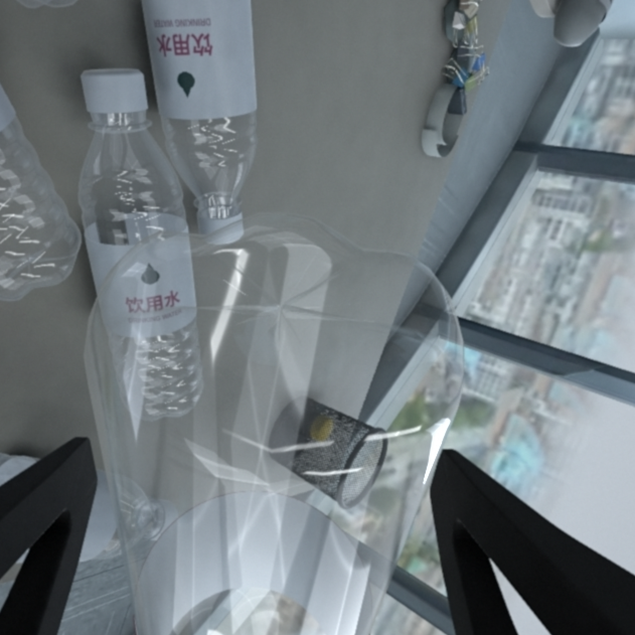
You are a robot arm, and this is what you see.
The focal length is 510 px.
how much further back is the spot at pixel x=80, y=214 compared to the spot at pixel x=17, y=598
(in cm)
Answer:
The spot at pixel x=80, y=214 sits 20.8 centimeters further back.
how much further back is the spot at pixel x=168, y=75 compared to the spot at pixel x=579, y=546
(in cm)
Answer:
The spot at pixel x=168, y=75 sits 20.7 centimeters further back.
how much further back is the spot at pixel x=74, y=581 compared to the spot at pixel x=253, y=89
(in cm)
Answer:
The spot at pixel x=74, y=581 sits 107.0 centimeters further back.
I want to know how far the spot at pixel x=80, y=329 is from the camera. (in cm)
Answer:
Depth: 31.6 centimeters.
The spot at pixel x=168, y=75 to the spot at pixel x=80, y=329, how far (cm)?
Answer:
16.0 centimeters
